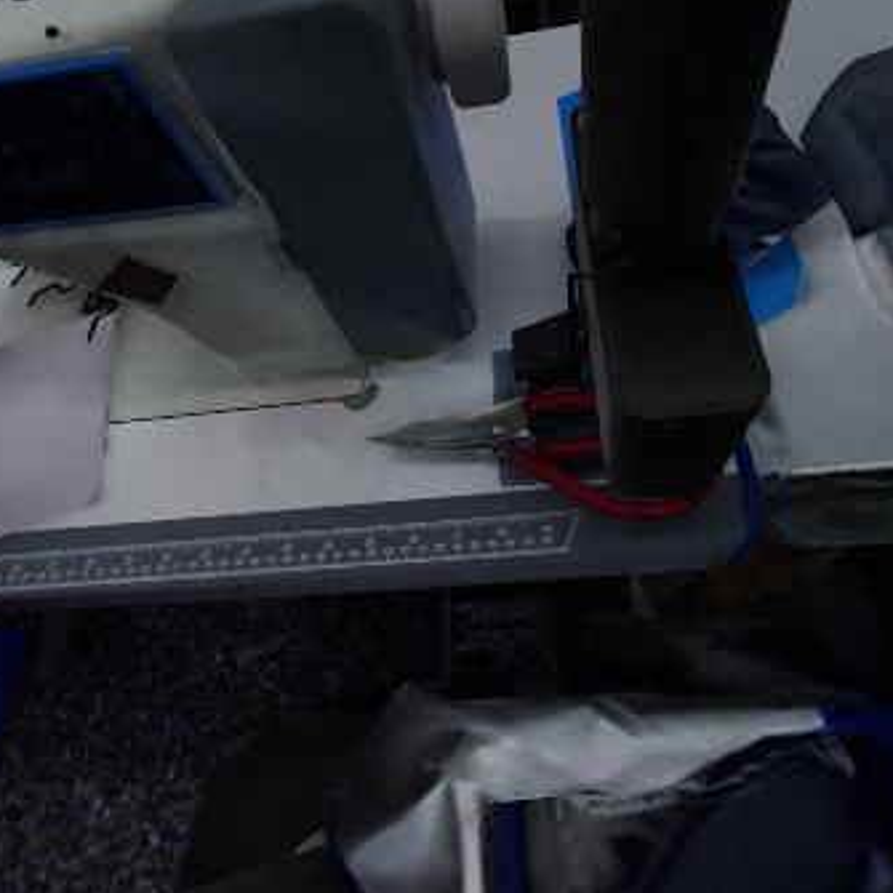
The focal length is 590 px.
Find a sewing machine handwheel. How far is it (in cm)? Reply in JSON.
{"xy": [457, 33], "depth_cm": 24.3}
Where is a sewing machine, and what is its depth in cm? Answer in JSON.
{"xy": [291, 177], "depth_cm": 26.7}
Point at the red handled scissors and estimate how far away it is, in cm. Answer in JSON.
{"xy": [499, 438], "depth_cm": 33.3}
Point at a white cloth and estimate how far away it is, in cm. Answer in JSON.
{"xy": [414, 838], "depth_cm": 55.0}
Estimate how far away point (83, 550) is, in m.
0.360
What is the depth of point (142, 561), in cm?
35.0
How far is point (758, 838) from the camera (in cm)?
60.5
